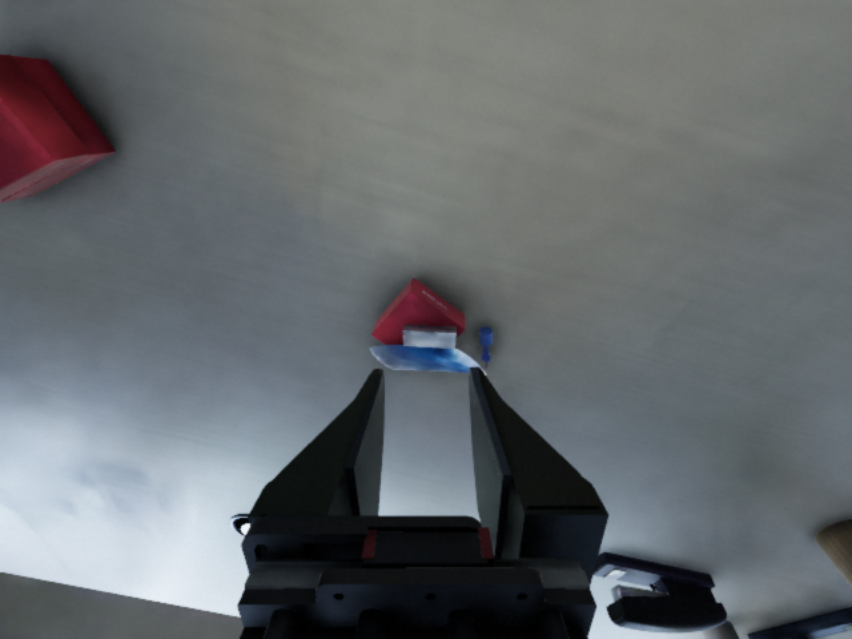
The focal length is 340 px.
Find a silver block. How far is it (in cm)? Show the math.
Position in the image: (443, 337)
Edge pixels: (403, 335), (455, 337)
Apparent span = sqrt((455 - 403)**2 + (337 - 335)**2) = 52 px
True span ~ 2.9 cm
Distance from the camera = focal length * true span / apparent span = 340 * 2.9 / 52 = 19.0 cm
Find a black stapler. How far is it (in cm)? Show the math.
Position in the image: (690, 607)
Edge pixels: (611, 588), (726, 613)
Apparent span = sqrt((726 - 611)**2 + (613 - 588)**2) = 118 px
True span ~ 11.4 cm
Distance from the camera = focal length * true span / apparent span = 340 * 11.4 / 118 = 32.8 cm
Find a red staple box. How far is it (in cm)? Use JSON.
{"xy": [80, 123], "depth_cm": 15.9}
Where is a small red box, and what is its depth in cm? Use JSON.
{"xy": [422, 310], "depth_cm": 19.0}
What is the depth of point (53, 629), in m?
0.279
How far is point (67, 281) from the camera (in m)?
0.221
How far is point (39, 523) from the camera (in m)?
0.440
